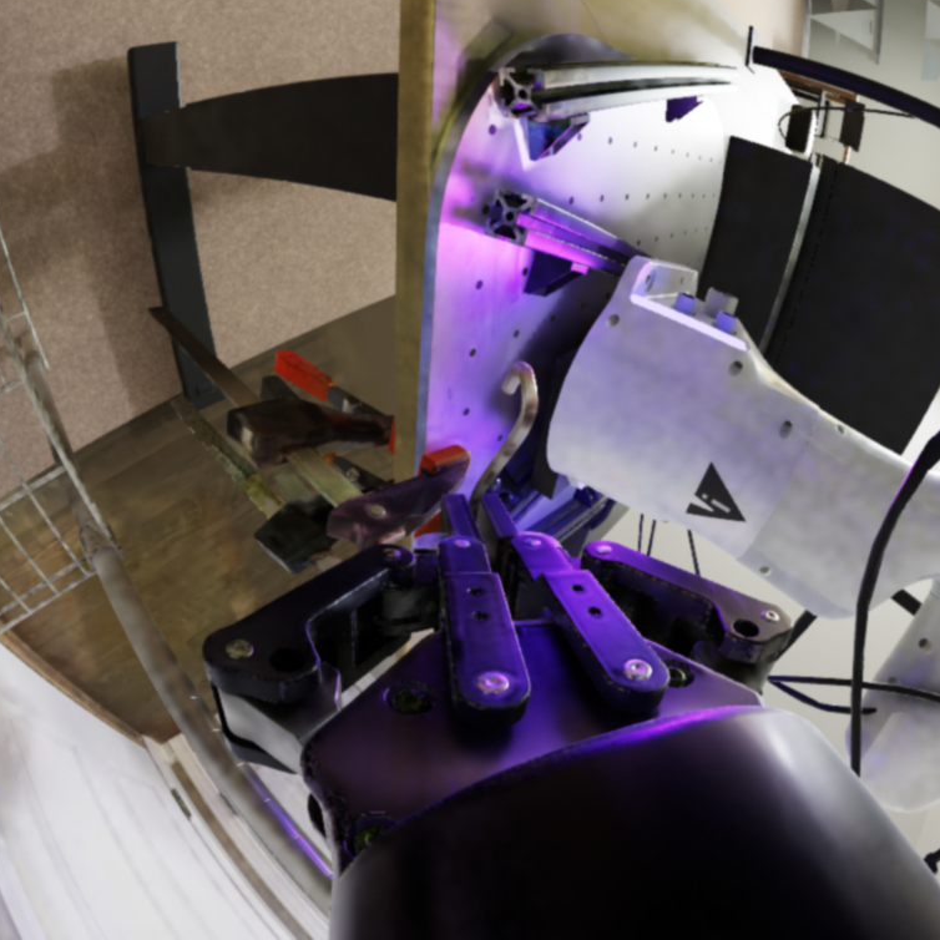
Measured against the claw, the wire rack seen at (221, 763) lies left.
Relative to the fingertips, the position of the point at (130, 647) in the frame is lower.
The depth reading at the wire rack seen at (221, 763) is 0.219 m.
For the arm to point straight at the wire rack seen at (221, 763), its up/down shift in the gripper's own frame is 0.145 m down.
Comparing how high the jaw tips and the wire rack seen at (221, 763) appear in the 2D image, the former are higher.
